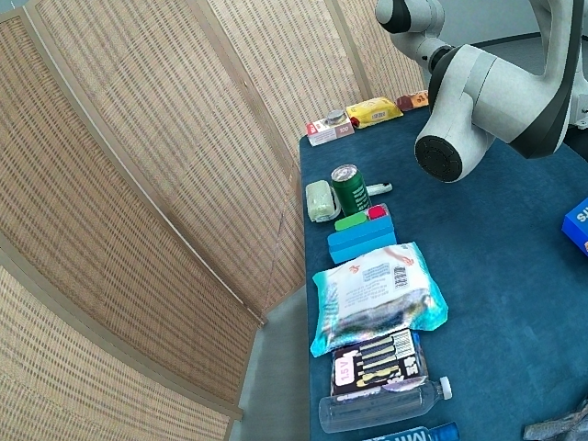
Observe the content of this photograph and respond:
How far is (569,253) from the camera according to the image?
338 mm

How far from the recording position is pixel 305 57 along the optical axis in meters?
0.933

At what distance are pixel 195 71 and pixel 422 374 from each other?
98.5 cm

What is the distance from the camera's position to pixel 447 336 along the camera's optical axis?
0.363 metres

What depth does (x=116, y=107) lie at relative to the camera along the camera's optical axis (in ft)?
2.494

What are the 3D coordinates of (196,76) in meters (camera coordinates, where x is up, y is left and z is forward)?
(0.467, 0.318, 0.843)

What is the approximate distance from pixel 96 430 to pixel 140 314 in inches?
15.56

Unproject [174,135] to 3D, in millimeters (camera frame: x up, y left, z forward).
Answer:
(281, 396, 891)

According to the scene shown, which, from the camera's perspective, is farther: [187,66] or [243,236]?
[243,236]

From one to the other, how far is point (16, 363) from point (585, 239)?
3.833 feet

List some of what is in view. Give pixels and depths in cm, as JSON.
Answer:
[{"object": "green drink can", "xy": [344, 190], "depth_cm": 56.0}, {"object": "plastic packet", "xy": [372, 292], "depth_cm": 41.5}, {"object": "clear bottle", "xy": [394, 407], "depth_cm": 28.6}, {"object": "maroon orange packet", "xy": [418, 98], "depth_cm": 85.9}, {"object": "yellow food packet", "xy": [371, 109], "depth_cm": 88.2}]

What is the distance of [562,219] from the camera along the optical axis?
0.382m

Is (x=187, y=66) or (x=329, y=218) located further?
(x=187, y=66)

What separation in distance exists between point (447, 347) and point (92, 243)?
870 mm

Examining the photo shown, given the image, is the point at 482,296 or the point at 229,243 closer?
the point at 482,296

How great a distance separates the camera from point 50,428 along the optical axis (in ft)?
1.386

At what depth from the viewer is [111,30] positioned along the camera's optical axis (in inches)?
25.44

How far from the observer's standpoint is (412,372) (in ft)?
1.127
